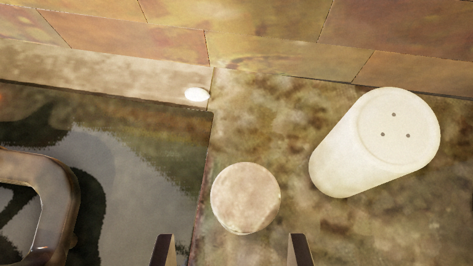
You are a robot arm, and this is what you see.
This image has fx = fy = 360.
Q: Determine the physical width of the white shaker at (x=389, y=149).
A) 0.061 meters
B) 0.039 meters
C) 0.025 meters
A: B)
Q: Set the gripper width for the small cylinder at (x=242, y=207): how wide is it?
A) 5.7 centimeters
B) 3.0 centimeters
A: B)
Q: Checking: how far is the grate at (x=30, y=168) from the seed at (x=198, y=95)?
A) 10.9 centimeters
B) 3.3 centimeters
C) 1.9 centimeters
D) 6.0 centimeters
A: A)
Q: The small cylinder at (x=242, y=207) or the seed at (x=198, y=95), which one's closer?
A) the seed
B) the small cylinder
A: B)
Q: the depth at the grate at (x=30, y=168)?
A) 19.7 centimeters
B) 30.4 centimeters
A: A)
